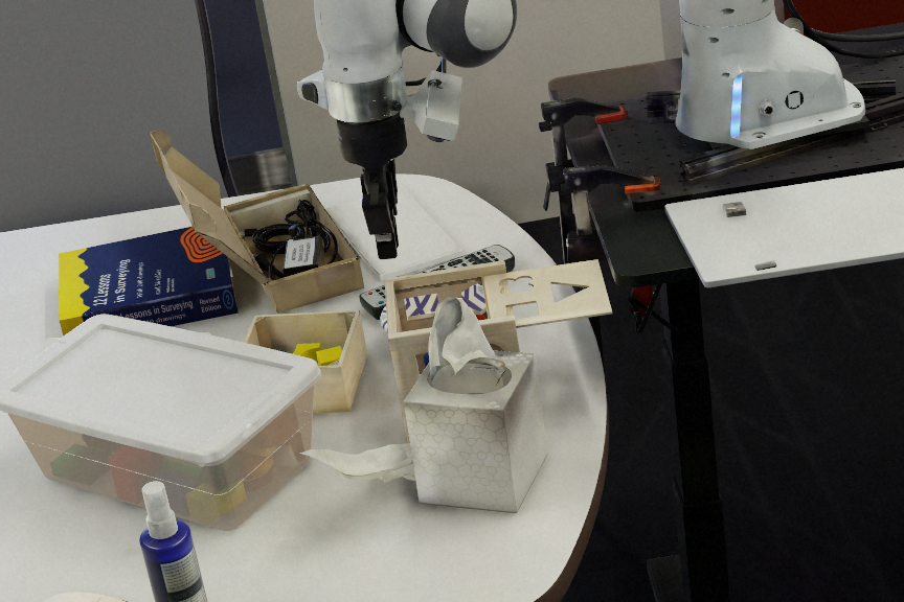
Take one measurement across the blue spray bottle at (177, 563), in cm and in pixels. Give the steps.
True span ≈ 4.9 cm
Opposite edges: (147, 571), (197, 559)
Apparent span = sqrt((197 - 147)^2 + (571 - 559)^2) = 51 px
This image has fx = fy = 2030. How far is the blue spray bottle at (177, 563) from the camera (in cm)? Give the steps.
Distance from the camera = focal length * true span / apparent span = 2030 * 4.9 / 51 = 195.0 cm
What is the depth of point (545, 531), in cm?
209.0
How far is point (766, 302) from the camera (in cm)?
390.8
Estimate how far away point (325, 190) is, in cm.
288.7
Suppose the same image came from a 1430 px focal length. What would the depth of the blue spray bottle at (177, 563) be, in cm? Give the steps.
Distance from the camera = focal length * true span / apparent span = 1430 * 4.9 / 51 = 137.4 cm
